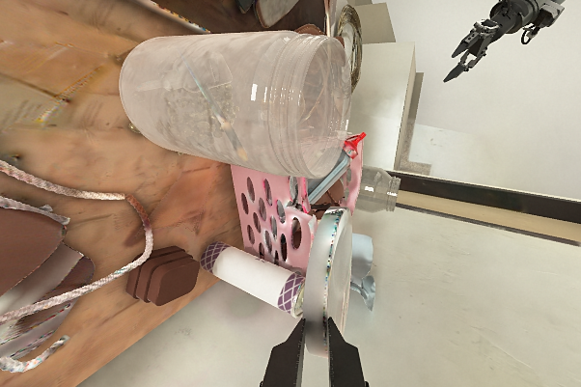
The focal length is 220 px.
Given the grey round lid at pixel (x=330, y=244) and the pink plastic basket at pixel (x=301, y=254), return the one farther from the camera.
pink plastic basket
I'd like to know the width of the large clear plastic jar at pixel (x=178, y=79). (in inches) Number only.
4.1
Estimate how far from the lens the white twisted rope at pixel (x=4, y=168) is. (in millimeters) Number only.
150
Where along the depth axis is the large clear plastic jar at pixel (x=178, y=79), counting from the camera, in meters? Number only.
0.169
